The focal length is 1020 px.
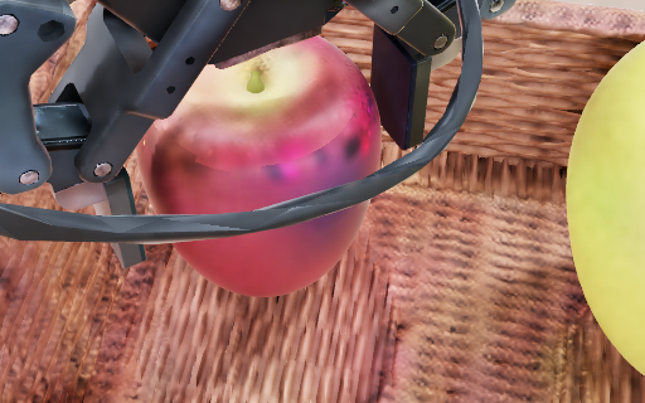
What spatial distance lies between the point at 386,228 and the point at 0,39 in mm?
179

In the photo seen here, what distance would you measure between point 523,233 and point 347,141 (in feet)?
0.336

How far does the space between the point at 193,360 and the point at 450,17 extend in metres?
0.134

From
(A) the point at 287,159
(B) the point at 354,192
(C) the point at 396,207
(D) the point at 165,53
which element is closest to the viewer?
(B) the point at 354,192

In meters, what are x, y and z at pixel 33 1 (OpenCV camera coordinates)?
(-0.059, -0.041, 0.208)

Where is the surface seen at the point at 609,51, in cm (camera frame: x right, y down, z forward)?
(9.7, -5.1, 34.3)

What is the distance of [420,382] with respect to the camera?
1.049 ft

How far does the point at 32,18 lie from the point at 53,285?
0.119 m

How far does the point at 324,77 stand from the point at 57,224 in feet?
0.459

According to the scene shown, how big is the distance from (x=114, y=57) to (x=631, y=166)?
0.425 ft

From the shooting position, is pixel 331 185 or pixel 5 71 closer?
pixel 5 71

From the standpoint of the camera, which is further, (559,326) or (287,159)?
(559,326)

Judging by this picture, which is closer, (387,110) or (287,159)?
(287,159)

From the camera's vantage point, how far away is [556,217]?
0.362m

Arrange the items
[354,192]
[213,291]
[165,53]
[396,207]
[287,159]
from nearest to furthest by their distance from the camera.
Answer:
1. [354,192]
2. [165,53]
3. [287,159]
4. [213,291]
5. [396,207]

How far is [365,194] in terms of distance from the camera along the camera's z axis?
207 mm

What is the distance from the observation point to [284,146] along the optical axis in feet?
0.899

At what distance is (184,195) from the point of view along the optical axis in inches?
11.05

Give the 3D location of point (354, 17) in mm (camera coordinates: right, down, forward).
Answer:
(11, -63, 348)

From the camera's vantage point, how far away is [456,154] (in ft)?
1.251

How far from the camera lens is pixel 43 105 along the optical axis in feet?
0.835

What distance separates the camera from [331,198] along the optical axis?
0.202 metres

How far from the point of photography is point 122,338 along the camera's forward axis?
0.329 metres
